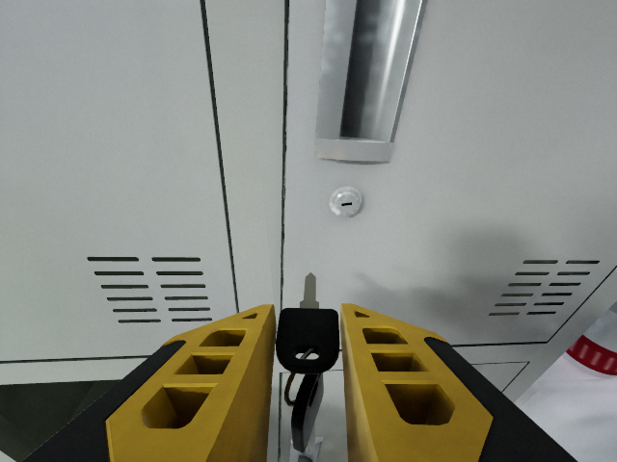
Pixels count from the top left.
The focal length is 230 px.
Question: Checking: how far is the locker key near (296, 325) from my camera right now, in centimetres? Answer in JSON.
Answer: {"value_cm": 8.5}

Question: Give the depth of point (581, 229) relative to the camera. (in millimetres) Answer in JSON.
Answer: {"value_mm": 162}

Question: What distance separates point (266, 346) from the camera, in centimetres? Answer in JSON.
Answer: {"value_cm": 7.7}

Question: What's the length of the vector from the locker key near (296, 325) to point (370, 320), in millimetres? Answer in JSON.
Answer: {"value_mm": 27}

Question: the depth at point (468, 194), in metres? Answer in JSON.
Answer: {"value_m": 0.141}

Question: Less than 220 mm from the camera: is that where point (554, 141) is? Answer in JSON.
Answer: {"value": true}

